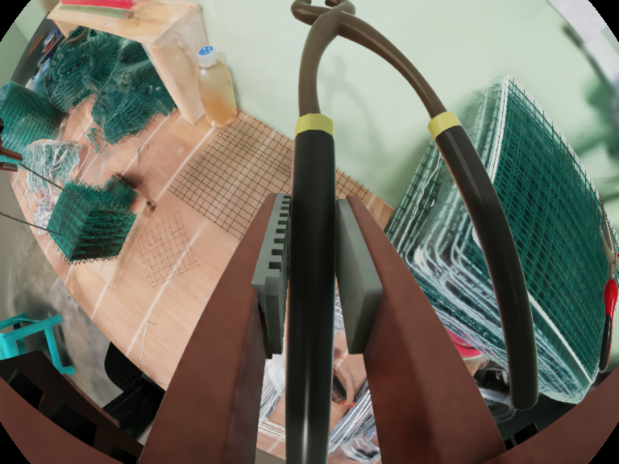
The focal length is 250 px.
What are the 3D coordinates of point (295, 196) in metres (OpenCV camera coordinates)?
(-0.004, -0.010, 0.071)

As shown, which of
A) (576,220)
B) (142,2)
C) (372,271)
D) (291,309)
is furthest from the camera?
(142,2)

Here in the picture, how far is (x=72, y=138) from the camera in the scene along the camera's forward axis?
39.4cm

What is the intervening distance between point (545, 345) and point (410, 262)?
12.2 centimetres

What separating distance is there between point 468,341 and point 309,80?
0.888 feet

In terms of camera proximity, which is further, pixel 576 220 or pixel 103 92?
pixel 103 92

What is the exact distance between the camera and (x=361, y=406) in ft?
1.25

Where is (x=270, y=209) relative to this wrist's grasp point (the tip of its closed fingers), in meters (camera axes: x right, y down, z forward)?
(-0.011, -0.003, -0.015)

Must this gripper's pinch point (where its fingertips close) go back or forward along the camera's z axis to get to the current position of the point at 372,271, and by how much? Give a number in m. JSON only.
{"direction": "back", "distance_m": 0.036}

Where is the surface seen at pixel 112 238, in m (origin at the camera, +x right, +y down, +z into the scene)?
(-0.332, 0.012, 0.331)

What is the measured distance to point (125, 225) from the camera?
1.172 ft

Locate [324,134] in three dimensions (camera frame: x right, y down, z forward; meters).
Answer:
(0.005, -0.030, 0.073)

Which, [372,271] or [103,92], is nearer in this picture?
[372,271]

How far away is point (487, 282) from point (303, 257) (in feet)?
0.33

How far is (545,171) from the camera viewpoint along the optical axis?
0.12 meters

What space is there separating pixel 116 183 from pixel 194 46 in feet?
0.98

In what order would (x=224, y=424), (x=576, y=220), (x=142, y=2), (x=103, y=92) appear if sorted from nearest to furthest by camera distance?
(x=224, y=424) → (x=576, y=220) → (x=142, y=2) → (x=103, y=92)

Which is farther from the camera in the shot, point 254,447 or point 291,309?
point 291,309

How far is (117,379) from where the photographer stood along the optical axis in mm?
698

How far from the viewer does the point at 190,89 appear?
35.2cm

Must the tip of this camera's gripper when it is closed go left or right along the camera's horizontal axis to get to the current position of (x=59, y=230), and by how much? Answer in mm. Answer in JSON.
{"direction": "left", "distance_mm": 371}

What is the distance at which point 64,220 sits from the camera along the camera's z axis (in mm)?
241

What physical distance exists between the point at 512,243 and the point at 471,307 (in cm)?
7.2

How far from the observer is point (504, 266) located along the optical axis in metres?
0.07

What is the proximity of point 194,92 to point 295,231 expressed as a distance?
0.44m

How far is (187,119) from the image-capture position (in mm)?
424

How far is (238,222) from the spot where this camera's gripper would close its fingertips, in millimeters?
358
